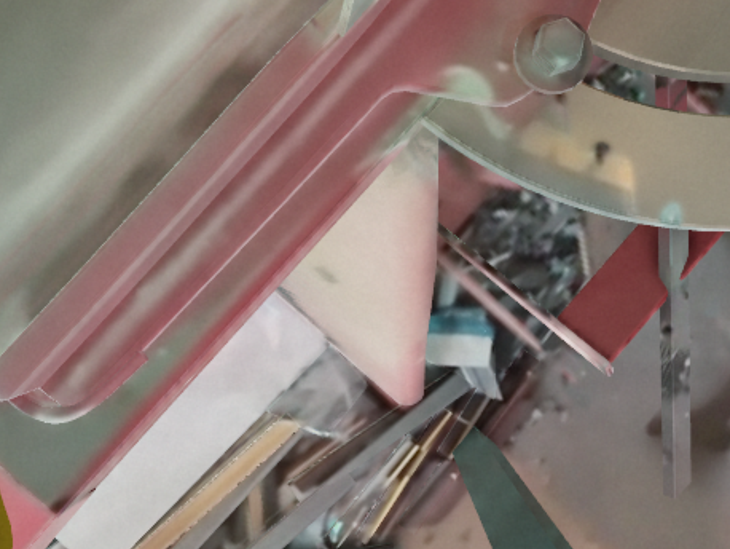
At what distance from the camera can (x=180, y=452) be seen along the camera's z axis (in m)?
1.042

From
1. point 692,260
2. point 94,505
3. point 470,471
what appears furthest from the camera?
point 94,505

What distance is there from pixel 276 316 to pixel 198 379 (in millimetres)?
112

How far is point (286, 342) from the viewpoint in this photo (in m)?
1.056

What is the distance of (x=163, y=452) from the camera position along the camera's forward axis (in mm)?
1039

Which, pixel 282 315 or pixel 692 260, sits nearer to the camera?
pixel 692 260

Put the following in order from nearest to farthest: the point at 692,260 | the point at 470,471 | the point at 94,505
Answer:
the point at 692,260, the point at 470,471, the point at 94,505

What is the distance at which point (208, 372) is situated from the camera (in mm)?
1045

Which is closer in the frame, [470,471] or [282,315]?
[470,471]

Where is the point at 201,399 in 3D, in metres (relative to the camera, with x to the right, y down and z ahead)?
(-0.184, 0.142, 1.044)

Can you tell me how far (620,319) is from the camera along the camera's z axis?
0.726m

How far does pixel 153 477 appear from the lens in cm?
103.8

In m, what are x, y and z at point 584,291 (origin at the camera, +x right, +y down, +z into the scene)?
(0.182, 0.014, 0.747)

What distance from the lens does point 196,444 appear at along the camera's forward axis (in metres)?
1.044

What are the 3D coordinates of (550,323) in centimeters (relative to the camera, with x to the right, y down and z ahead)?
(15.4, 4.0, 74.5)

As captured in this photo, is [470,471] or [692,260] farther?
[470,471]

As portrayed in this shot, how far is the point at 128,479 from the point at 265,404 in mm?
170

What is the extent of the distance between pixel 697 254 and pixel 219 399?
1.857 ft

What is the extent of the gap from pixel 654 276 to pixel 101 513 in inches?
26.10

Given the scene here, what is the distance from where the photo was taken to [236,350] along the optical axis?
3.442ft

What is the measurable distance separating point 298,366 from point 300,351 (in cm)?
1.7

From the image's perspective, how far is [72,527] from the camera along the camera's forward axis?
3.375ft

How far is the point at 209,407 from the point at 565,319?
18.46 inches
